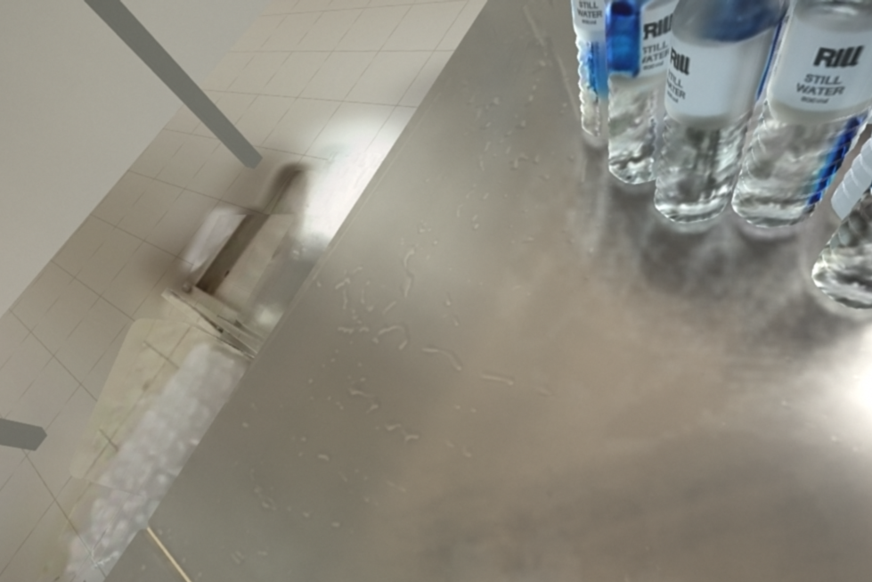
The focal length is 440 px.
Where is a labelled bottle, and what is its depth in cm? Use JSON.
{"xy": [702, 42], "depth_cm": 27.0}
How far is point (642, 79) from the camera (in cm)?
35.0
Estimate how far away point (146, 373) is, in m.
1.52
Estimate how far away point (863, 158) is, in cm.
32.1
